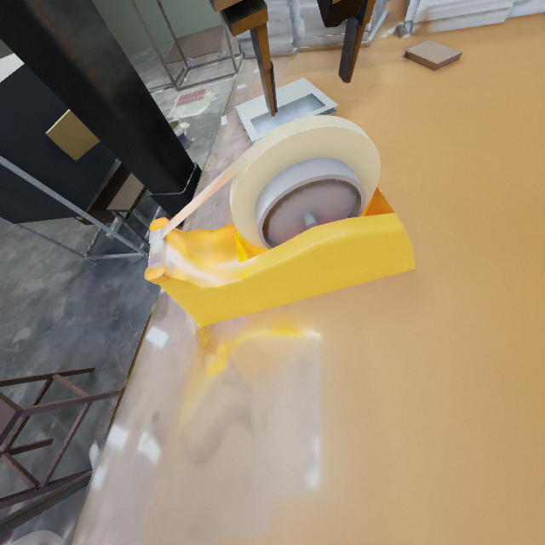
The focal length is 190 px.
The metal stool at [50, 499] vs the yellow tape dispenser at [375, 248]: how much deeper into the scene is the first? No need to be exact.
39 cm

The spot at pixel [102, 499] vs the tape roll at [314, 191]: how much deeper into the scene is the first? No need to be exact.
3 cm

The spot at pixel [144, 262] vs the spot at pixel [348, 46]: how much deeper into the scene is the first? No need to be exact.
139 cm

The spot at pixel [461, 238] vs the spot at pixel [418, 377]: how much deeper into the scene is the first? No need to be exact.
4 cm

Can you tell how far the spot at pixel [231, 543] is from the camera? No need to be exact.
13 cm

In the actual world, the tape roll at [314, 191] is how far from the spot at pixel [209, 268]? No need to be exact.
10 cm

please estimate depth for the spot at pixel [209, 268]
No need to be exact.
16 cm

